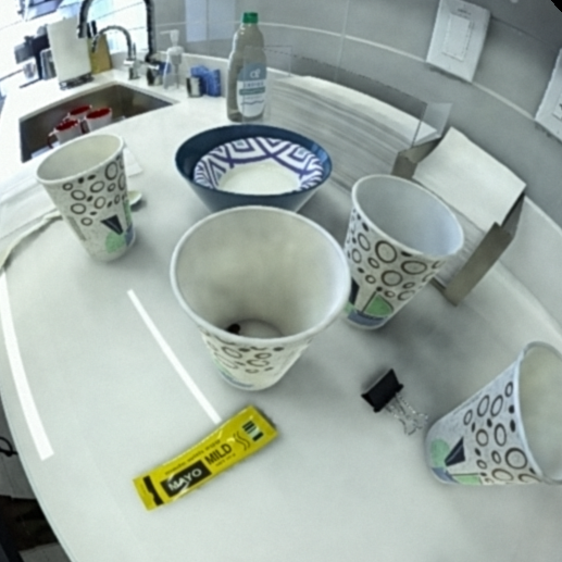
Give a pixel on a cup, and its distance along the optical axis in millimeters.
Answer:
(476, 439), 133 millimeters

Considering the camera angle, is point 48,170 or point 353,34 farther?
point 353,34

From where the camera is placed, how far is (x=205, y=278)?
17.8cm

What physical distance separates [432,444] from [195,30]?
94.9 cm

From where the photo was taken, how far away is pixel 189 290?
0.155m

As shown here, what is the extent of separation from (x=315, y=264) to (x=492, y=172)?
311mm

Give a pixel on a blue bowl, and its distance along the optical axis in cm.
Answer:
[198,149], 33.2 cm

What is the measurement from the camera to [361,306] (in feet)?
0.755

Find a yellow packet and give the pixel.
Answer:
(194, 465)

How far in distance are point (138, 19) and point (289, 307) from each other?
1205mm

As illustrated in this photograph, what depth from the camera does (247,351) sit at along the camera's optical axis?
12.9cm

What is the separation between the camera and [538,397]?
145 mm

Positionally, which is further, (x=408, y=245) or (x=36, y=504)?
(x=36, y=504)

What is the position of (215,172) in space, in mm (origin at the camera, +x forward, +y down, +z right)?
(342, -137, -79)

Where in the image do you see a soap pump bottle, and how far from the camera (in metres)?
[173,78], 0.618 metres

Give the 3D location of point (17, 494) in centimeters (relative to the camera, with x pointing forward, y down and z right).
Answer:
(56.5, 83.1, -98.4)

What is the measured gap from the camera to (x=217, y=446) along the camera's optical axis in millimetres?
173

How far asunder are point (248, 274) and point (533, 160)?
401 millimetres

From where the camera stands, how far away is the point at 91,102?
2.655 feet

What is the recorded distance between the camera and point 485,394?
14.6cm

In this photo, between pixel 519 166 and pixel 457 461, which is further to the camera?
pixel 519 166
